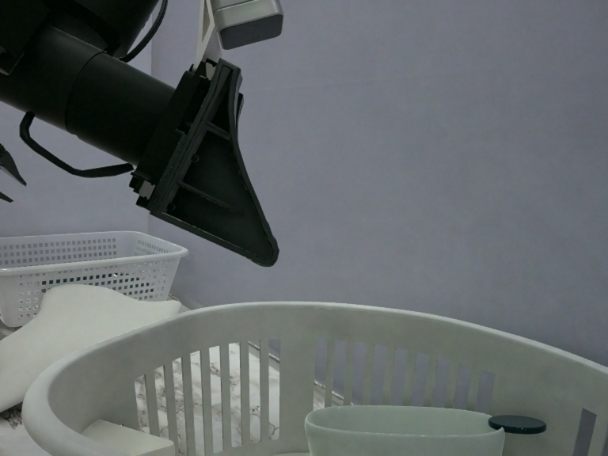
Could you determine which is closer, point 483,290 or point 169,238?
point 483,290

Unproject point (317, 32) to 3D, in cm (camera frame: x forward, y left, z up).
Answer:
(70.9, -1.9, 26.9)

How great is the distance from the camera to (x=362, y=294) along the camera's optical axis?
0.659 m

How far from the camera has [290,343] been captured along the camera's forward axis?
1.683 ft

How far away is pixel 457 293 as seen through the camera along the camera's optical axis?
545mm

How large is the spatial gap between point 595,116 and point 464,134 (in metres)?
0.128

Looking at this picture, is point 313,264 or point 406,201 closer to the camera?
point 406,201

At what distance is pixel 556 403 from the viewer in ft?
1.380

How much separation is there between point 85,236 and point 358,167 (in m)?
0.694

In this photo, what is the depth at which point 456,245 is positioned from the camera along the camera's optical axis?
1.784 feet

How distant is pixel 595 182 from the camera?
1.417 feet

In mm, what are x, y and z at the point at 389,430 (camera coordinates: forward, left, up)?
(466, -77, -183)

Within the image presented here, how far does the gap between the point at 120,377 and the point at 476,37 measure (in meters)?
0.451

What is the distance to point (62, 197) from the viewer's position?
1.101m

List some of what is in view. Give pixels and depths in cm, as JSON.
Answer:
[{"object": "white rectangular basket", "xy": [126, 254], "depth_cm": 114.2}, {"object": "white laundry basket", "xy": [61, 402], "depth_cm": 32.8}]

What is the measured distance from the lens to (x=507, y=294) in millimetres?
499

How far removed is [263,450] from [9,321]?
20.66 inches
